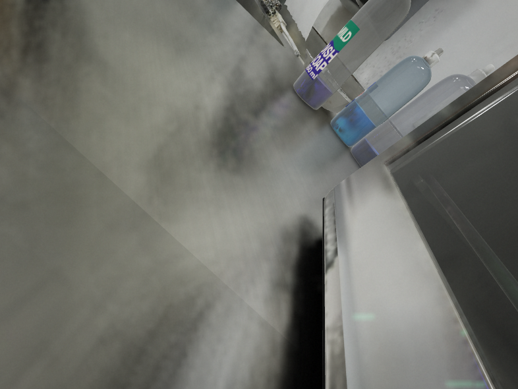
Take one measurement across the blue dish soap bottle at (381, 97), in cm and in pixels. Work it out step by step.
Actual size ≈ 7.8 cm
Endpoints: (371, 85), (394, 113)
Size in pixels = √((394 - 371)² + (113 - 85)²) = 36 px
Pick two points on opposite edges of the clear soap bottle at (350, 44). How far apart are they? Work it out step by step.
Actual size ≈ 7.4 cm
Endpoints: (338, 33), (366, 59)
Size in pixels = √((366 - 338)² + (59 - 33)²) = 38 px
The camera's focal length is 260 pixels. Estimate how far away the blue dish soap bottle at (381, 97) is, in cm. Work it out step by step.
Depth = focal length · actual size / size in pixels = 260 · 7.8 / 36 = 56.3 cm
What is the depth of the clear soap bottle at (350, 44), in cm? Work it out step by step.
Depth = focal length · actual size / size in pixels = 260 · 7.4 / 38 = 50.6 cm
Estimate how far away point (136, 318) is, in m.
0.095
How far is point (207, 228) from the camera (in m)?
0.146
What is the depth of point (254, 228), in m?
0.175
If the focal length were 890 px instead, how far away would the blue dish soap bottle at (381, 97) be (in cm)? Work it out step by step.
Depth = focal length · actual size / size in pixels = 890 · 7.8 / 36 = 192.8 cm
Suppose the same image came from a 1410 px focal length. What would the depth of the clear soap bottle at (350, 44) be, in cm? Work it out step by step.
Depth = focal length · actual size / size in pixels = 1410 · 7.4 / 38 = 274.6 cm
